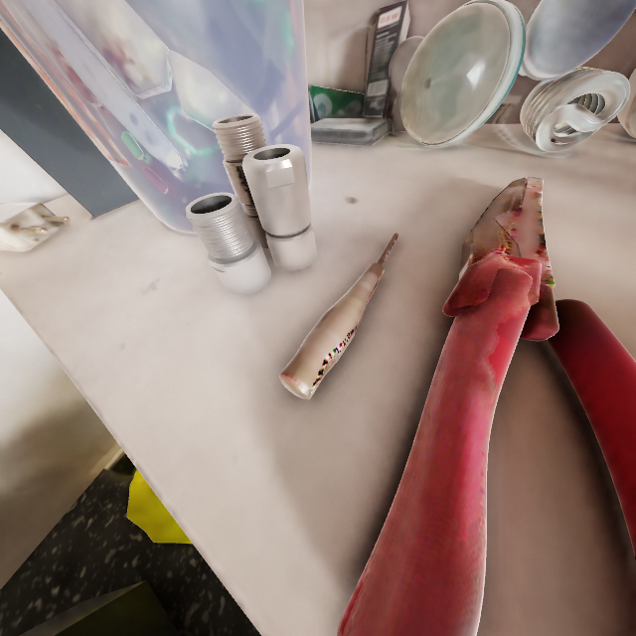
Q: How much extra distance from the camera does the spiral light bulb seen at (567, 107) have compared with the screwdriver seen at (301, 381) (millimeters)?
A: Around 89 mm
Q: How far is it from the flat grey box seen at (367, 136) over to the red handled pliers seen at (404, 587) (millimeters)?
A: Around 326 mm
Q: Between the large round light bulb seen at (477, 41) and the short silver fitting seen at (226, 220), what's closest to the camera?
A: The short silver fitting
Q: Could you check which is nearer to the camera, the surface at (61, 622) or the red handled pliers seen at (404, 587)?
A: The red handled pliers seen at (404, 587)
